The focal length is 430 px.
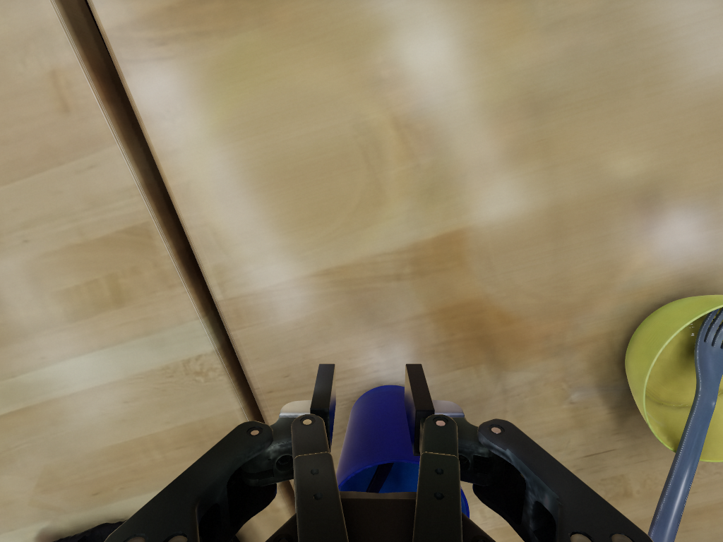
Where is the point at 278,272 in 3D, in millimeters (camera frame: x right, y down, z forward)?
(-59, 1, 307)

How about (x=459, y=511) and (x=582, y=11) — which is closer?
(x=459, y=511)

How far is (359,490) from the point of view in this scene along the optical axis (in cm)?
30.1

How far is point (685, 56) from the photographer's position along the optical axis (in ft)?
0.873

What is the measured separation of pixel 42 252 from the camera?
30.3cm

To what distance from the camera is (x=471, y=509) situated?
364mm

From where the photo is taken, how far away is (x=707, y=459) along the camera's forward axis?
0.292 m

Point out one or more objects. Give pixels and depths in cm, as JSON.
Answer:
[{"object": "blue-grey fork", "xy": [695, 438], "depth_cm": 28.6}]

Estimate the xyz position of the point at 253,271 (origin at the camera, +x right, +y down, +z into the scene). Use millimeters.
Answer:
(-78, 0, 307)

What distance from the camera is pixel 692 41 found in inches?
10.38

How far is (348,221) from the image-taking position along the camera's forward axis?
296 millimetres

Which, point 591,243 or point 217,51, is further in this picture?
point 591,243

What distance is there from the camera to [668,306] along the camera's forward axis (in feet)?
0.981

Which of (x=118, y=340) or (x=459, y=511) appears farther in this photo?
(x=118, y=340)

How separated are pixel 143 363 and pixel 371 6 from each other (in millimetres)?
297

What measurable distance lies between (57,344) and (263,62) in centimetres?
25.7

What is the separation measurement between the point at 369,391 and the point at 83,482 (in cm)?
25.6

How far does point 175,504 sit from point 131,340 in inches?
9.47
